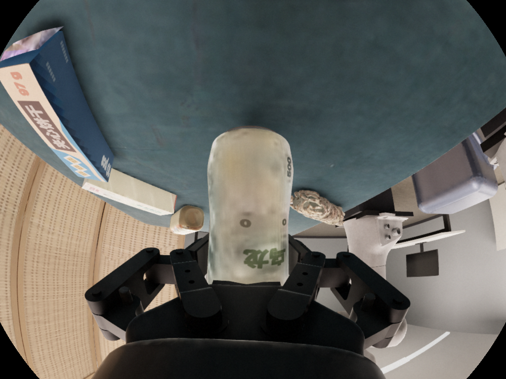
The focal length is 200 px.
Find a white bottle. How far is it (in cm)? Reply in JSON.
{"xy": [238, 246], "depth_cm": 10.7}
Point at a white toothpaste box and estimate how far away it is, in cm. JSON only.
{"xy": [132, 186], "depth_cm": 30.6}
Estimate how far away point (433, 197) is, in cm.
32.4
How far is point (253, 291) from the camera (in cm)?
7.5
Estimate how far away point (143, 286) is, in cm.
8.3
